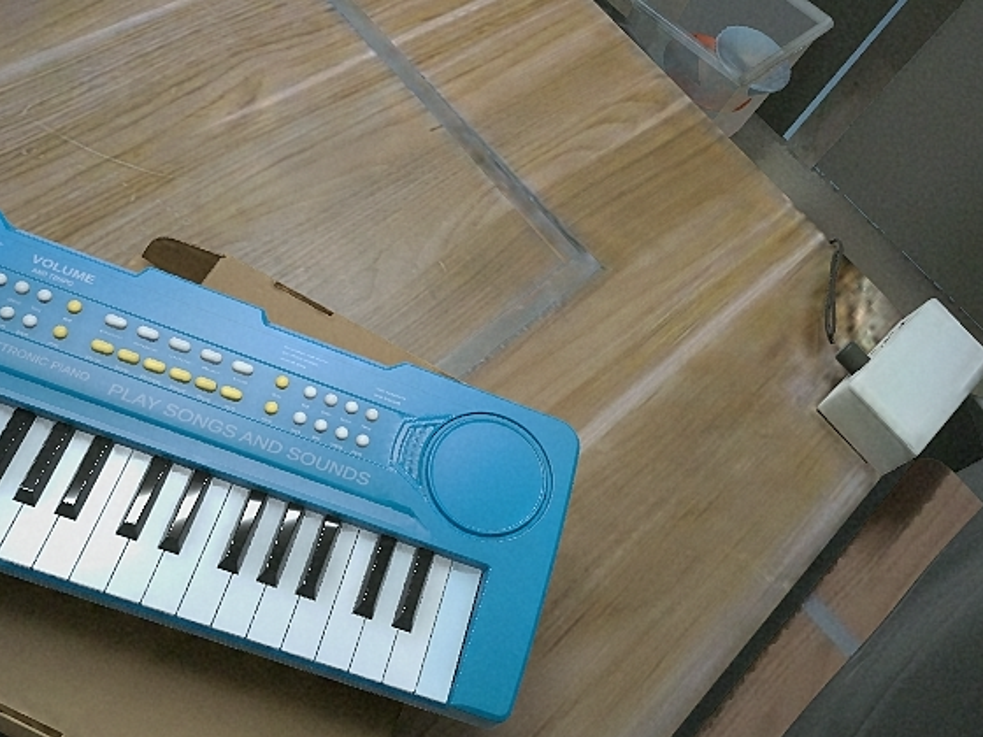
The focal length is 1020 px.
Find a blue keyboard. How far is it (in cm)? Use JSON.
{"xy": [344, 532], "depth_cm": 49.8}
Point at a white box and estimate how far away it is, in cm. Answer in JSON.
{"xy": [901, 395], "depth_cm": 76.4}
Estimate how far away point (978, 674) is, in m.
0.55
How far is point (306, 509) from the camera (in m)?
0.50
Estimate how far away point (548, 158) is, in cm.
82.0
